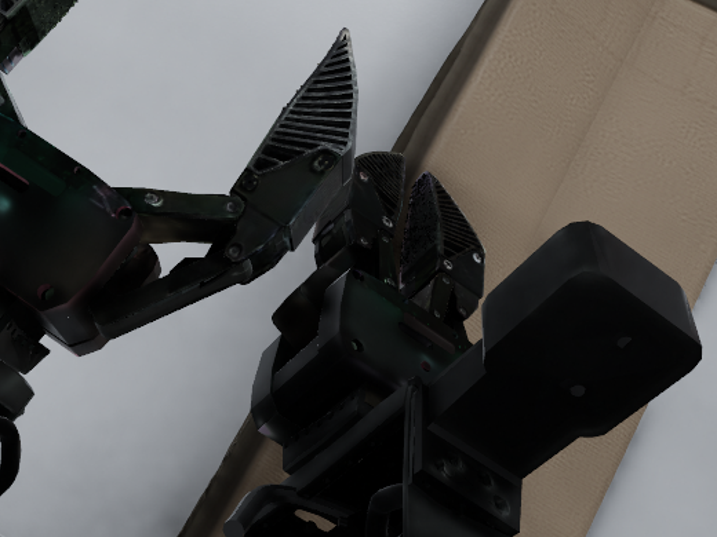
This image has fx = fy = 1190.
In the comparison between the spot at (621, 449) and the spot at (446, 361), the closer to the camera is the spot at (446, 361).
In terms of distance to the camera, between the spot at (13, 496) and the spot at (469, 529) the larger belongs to the spot at (13, 496).
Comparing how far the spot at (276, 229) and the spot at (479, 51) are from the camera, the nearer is the spot at (276, 229).
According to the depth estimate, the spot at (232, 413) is 59.2 centimeters from the camera.
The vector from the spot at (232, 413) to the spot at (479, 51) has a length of 21.8 centimeters.
